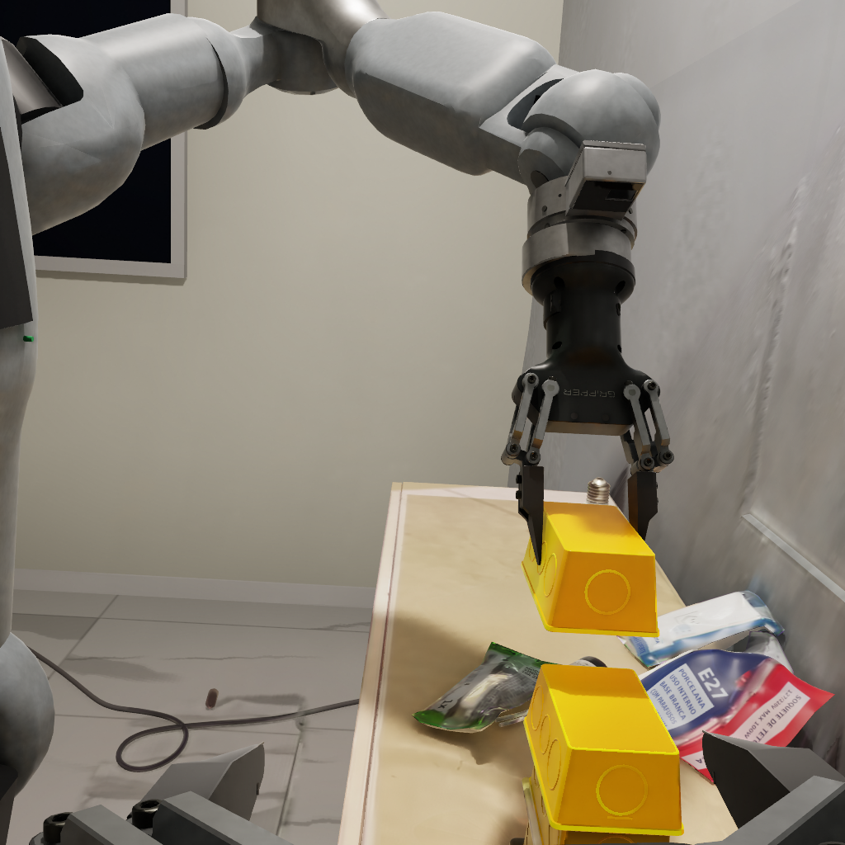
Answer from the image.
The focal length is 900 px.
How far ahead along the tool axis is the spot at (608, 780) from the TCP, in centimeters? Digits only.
22.8

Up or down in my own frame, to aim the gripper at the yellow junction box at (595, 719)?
down

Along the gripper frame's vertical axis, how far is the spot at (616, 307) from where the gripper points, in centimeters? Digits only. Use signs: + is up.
15.9

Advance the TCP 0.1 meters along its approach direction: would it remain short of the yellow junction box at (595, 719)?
Yes

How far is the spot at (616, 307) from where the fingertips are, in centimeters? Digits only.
41.4

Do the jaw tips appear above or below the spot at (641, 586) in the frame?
Below

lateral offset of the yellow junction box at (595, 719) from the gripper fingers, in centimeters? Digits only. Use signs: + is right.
7.4

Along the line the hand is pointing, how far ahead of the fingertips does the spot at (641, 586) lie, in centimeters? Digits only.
28.6

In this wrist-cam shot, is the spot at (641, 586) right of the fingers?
Yes

